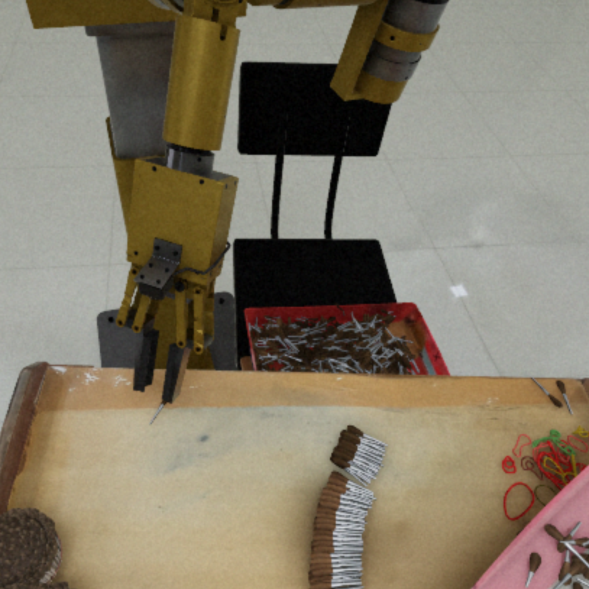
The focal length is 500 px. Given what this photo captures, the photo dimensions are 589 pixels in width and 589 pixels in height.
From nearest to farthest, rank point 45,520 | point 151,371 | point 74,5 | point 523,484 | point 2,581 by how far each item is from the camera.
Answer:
point 2,581
point 45,520
point 151,371
point 523,484
point 74,5

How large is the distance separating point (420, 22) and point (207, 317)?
1.240 ft

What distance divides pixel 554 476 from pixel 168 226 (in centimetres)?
49.8

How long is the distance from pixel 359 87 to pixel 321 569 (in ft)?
1.74

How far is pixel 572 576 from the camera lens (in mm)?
454

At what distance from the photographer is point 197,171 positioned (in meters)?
0.42

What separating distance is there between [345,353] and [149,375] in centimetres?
44.2

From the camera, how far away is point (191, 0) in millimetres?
380

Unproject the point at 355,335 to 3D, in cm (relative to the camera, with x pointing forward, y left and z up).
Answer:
(92.4, -10.5, -7.6)

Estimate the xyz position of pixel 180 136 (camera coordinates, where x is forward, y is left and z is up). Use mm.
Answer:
(406, 94, 125)

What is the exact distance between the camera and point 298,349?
882 mm

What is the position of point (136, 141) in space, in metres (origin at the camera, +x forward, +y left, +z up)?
(0.874, 0.279, 0.265)

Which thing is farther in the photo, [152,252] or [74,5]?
[74,5]

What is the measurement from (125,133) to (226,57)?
0.53 meters

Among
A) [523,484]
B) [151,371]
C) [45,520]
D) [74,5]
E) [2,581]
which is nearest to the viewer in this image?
[2,581]

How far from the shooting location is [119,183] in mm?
917

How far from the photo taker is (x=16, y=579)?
39.9cm

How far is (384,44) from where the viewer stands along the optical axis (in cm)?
57.4

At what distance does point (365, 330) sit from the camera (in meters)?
0.94

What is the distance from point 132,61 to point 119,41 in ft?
0.11

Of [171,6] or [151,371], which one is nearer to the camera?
[171,6]

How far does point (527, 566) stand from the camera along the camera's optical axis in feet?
1.51
